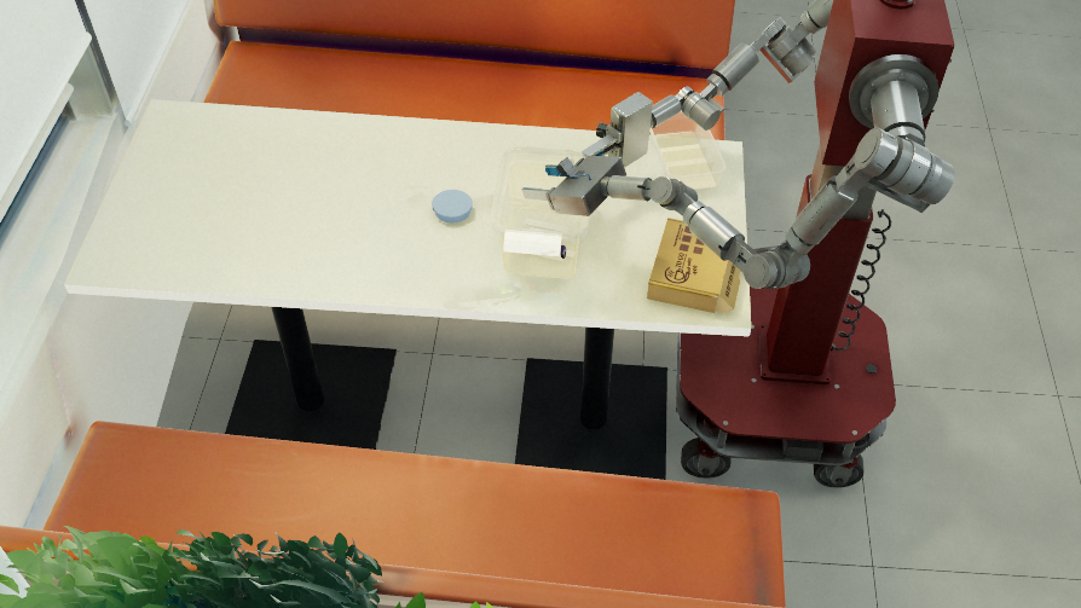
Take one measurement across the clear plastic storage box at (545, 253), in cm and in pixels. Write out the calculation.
Actual size ≈ 15.4 cm
Edge pixels: (502, 251), (576, 256)
Size in pixels = sqrt((576 - 502)^2 + (256 - 251)^2) = 74 px
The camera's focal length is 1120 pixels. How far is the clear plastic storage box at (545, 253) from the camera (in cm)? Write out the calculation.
Depth = focal length * actual size / size in pixels = 1120 * 15.4 / 74 = 233.1 cm
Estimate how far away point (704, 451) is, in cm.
283.8
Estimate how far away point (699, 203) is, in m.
2.092
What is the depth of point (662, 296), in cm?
232.8
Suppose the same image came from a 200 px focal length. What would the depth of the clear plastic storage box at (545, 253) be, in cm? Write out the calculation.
Depth = focal length * actual size / size in pixels = 200 * 15.4 / 74 = 41.6 cm
